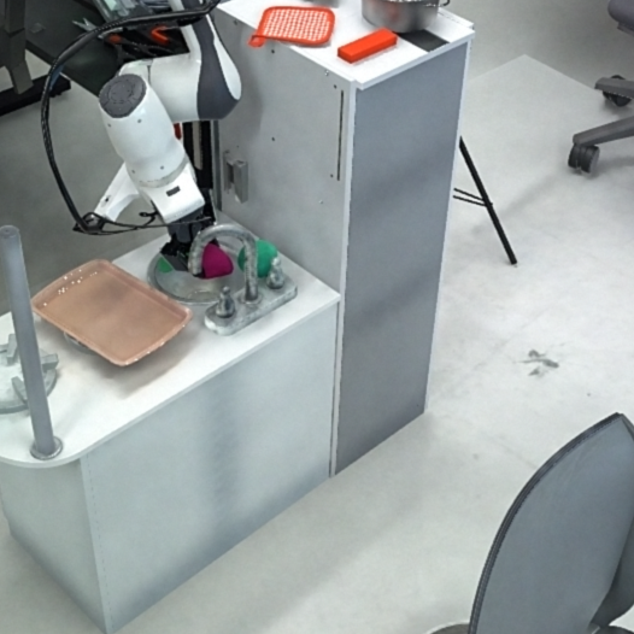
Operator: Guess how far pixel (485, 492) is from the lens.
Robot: Roughly 2.12 metres.
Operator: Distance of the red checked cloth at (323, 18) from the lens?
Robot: The camera is 1.71 metres from the red checked cloth at (323, 18).
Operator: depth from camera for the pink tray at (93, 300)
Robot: Around 1.77 metres.
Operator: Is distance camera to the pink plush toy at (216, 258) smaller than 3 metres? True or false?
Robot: true
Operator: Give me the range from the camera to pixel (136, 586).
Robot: 1.87 metres.
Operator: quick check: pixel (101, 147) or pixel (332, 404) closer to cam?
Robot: Pixel (332, 404) is closer to the camera.
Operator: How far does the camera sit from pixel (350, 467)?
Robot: Pixel (350, 467) sits about 2.16 metres away.
